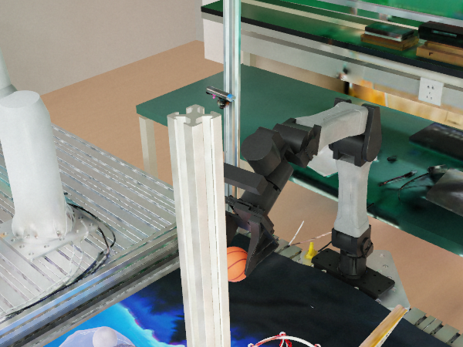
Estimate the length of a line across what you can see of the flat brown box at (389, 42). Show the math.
Physical size ~ 17.6 cm
Endpoints: (360, 41), (417, 43)
Size in the image = sqrt((417 - 360)**2 + (43 - 41)**2) = 57 px
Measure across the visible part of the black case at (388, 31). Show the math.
Physical size ~ 14.8 cm
Endpoints: (365, 26), (411, 36)
Size in the image = sqrt((411 - 365)**2 + (36 - 26)**2) = 47 px
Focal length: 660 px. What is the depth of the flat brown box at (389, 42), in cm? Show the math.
Depth = focal length * physical size / size in the image = 660 * 17.6 / 57 = 203.8 cm
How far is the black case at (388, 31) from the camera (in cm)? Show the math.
Depth = focal length * physical size / size in the image = 660 * 14.8 / 47 = 207.8 cm
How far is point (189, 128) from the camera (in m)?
0.478
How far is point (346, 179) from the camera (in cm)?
141.9
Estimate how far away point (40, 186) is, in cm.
166.9
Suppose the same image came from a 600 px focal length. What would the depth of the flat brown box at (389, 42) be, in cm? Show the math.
Depth = focal length * physical size / size in the image = 600 * 17.6 / 57 = 185.3 cm
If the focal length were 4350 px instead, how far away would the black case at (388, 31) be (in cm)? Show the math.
Depth = focal length * physical size / size in the image = 4350 * 14.8 / 47 = 1369.8 cm
